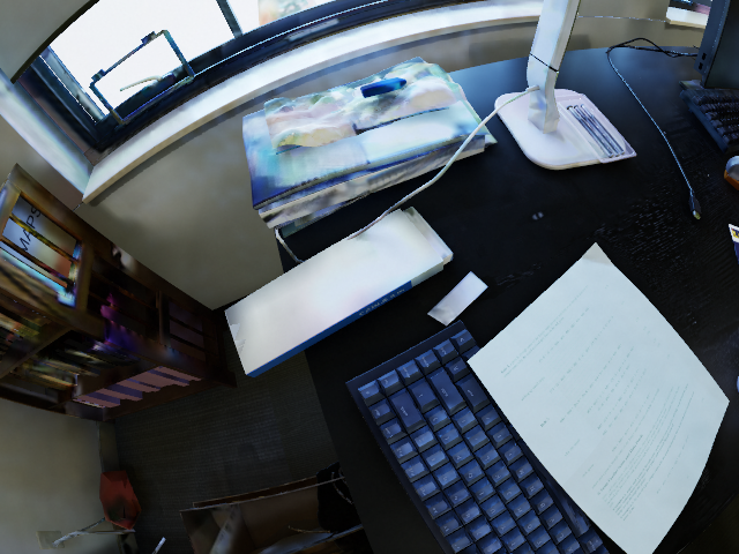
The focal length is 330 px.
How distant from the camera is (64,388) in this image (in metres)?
0.776

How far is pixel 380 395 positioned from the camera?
268mm

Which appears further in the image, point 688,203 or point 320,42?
point 320,42

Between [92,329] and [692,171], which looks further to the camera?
[92,329]

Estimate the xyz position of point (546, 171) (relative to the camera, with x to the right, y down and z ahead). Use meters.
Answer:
(0.237, -0.141, 0.385)

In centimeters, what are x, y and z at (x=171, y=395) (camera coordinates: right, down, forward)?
(-74.5, 44.5, 104.0)

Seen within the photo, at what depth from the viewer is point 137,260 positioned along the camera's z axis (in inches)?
31.19

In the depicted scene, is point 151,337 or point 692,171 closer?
point 692,171

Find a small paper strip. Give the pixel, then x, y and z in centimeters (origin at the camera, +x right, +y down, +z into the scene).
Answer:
(467, 291), at (10.2, 1.5, 33.6)

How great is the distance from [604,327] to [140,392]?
1.457 metres

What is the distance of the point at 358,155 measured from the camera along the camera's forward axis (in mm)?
382

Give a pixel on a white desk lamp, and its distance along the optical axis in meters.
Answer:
(532,109), 0.392 meters

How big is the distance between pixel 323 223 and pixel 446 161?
17.6 centimetres

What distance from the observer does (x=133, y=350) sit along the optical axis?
0.657 m

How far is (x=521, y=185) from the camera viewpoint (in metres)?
0.383

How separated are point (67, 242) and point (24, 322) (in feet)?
0.734

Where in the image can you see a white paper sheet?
(575, 402)

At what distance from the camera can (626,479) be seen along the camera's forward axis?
0.196 m

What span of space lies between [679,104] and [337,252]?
0.755 m

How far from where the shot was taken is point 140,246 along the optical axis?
756 millimetres
